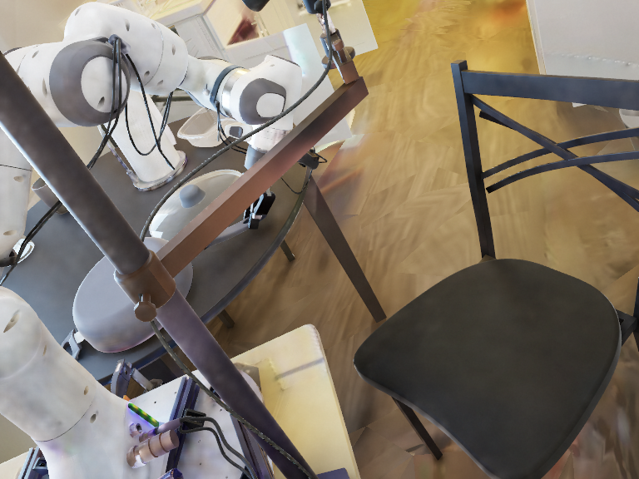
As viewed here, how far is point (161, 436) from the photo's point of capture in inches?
33.20

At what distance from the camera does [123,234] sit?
1.579 feet

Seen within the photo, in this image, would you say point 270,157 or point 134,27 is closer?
point 270,157

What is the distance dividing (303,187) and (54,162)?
94.9cm

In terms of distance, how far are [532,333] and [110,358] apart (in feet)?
2.729

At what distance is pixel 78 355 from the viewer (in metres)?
1.220

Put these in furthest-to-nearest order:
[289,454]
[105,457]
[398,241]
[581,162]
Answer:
1. [398,241]
2. [581,162]
3. [105,457]
4. [289,454]

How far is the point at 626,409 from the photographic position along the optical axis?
1477 mm

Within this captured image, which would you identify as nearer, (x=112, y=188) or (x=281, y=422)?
(x=281, y=422)

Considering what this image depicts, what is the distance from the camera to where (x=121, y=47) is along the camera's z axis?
0.785 meters

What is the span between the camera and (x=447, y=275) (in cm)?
203.7

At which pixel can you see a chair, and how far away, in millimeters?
(473, 372), 1159 millimeters

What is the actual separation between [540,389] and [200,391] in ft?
1.968

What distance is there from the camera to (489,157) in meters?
2.416

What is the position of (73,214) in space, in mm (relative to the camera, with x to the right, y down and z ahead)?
(-189, -19, 461)

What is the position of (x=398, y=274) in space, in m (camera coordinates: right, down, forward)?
(0.279, 0.123, 2.135)

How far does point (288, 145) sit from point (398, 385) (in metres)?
0.755

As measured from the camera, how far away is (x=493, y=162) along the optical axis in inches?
93.80
